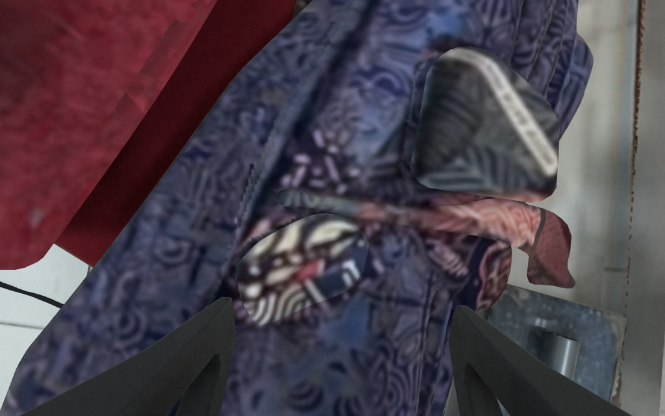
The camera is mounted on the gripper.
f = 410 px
**Need depth of the spot at (x=29, y=352) from the camera.
Options: 14.9 centimetres | 30.1 centimetres | 7.4 centimetres | 60.8 centimetres**
14.9 centimetres

**How far left or right should I steer the arm to line up with the spot at (x=29, y=352)?
Options: 11.4 centimetres right | 11.4 centimetres left**
11.4 centimetres left

**How far to go forward till I'm level with the spot at (x=42, y=1)?
Options: 6.3 centimetres | 3.4 centimetres**
6.3 centimetres

**Give the along-axis distance from the fingertip plane to the spot at (x=299, y=302). Use cm.**
1.8 centimetres

**If the end effector should aim straight at the spot at (x=42, y=1), what in-plane move is needed?
Options: 10.3 centimetres right, 7.9 centimetres down | 10.3 centimetres right, 7.9 centimetres up | 10.3 centimetres left, 7.9 centimetres up | 10.3 centimetres left, 7.9 centimetres down**
10.3 centimetres left, 7.9 centimetres up

**is the spot at (x=299, y=302) more right than the gripper fingers
Options: No | Yes**
No

